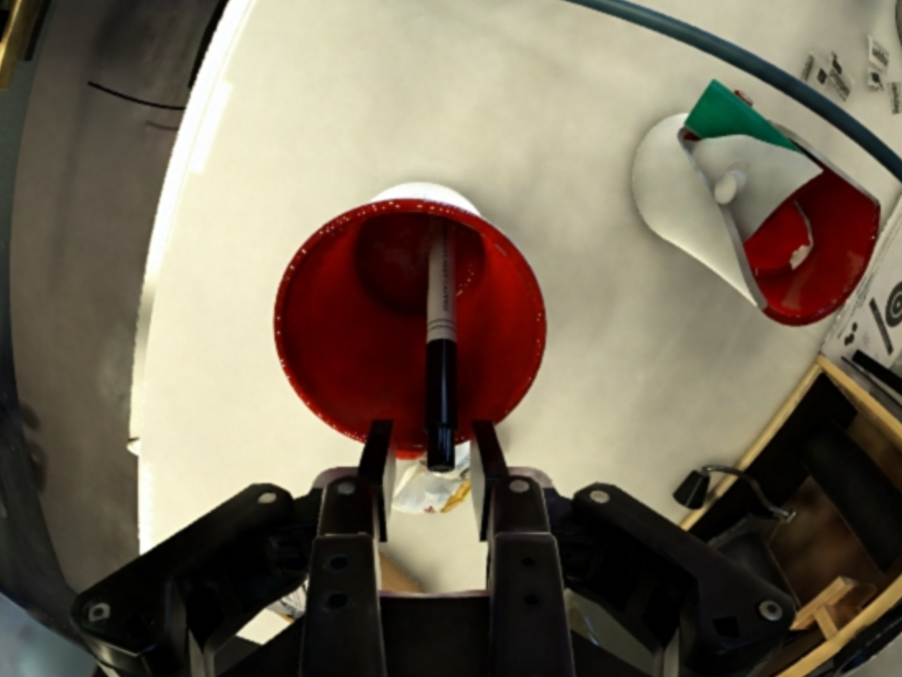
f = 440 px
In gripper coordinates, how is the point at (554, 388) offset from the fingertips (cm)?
right by 8.2 centimeters, down by 3.1 centimeters, forward by 12.8 centimeters
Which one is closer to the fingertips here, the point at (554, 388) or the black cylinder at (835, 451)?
the point at (554, 388)
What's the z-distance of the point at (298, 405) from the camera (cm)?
28.7 centimeters
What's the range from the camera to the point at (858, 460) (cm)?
22.3 centimeters
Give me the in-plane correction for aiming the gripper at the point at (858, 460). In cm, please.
right by 34.3 centimeters, down by 7.7 centimeters
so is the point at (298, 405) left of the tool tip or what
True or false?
true
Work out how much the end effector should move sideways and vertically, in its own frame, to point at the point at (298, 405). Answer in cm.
left by 8.7 centimeters, down by 4.6 centimeters
